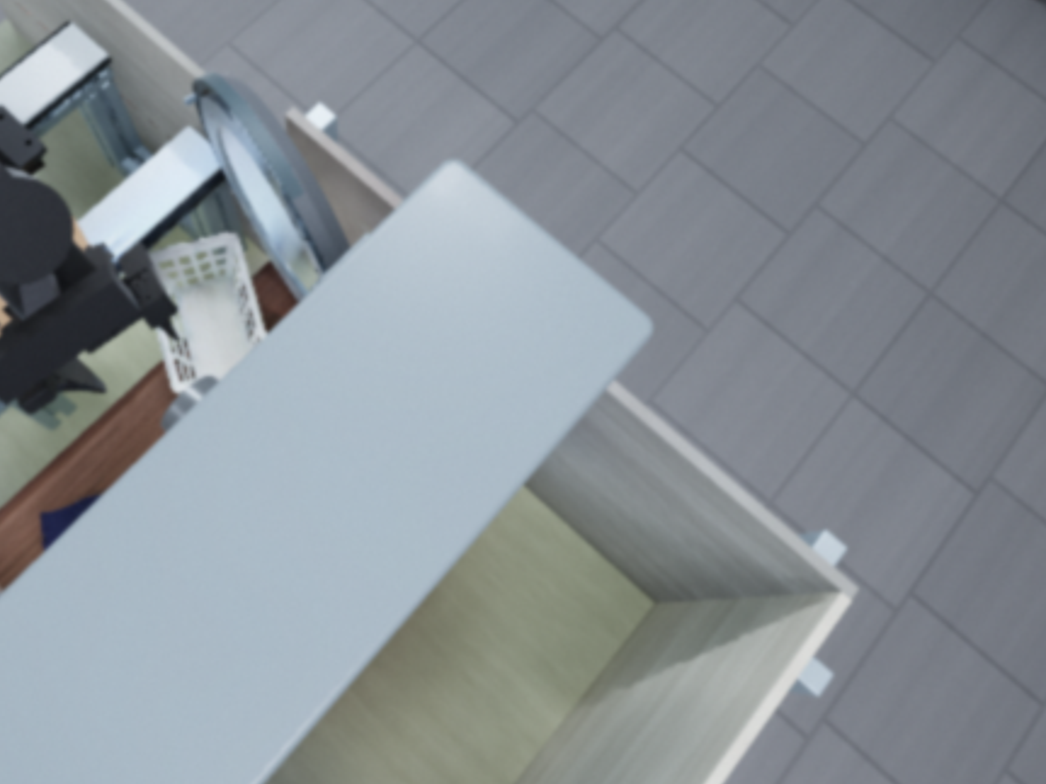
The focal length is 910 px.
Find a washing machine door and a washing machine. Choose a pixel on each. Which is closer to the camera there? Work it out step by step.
Washing machine door: pixel (297, 256), depth ≈ 77.0 cm
Washing machine: pixel (212, 620), depth ≈ 40.9 cm
Comparison: 40.9 < 77.0
Closer: washing machine
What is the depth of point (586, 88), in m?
2.069
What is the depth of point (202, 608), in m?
0.410
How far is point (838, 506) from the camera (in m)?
1.808
